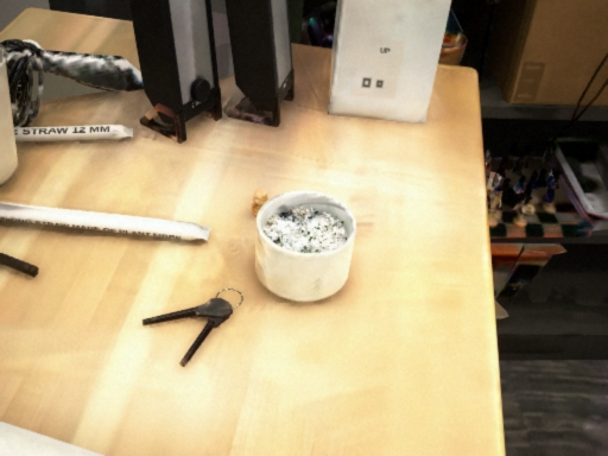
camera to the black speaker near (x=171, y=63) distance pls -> about 691 mm
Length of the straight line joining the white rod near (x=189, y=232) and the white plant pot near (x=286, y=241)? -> about 94 mm
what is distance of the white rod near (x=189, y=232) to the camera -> about 624 mm
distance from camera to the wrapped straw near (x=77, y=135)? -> about 726 mm
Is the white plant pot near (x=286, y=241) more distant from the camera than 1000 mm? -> no
